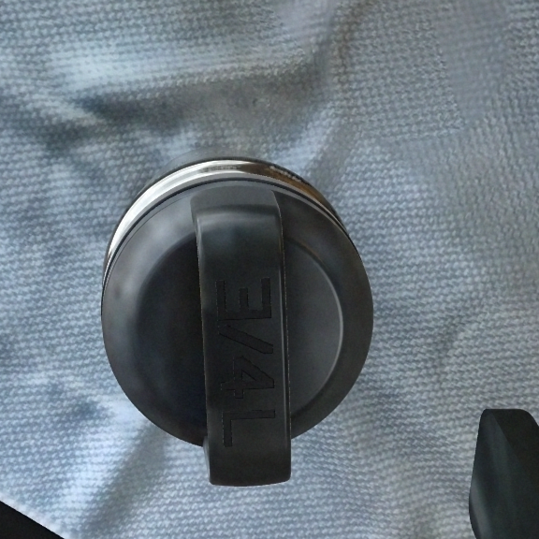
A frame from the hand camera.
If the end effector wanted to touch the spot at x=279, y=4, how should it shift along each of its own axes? The hand-frame displacement from the fingertips to the spot at x=279, y=4 is 4.6 cm to the right, 2.6 cm up and 35.1 cm forward.
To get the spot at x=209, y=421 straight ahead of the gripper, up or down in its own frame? In the tool frame, pointing straight at the spot at x=209, y=421 requires the gripper to move down.
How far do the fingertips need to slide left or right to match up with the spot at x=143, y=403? From here, 1.4 cm to the left.
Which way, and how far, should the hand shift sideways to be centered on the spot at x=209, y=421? Around 0.4 cm to the right.
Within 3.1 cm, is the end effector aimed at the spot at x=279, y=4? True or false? false
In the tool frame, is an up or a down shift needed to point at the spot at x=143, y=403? For pointing at the spot at x=143, y=403, the required vertical shift in the end effector's frame is down.
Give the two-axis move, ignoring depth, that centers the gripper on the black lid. Go 1.2 cm to the right and 0.6 cm up.
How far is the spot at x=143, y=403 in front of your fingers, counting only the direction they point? 7.6 cm more.
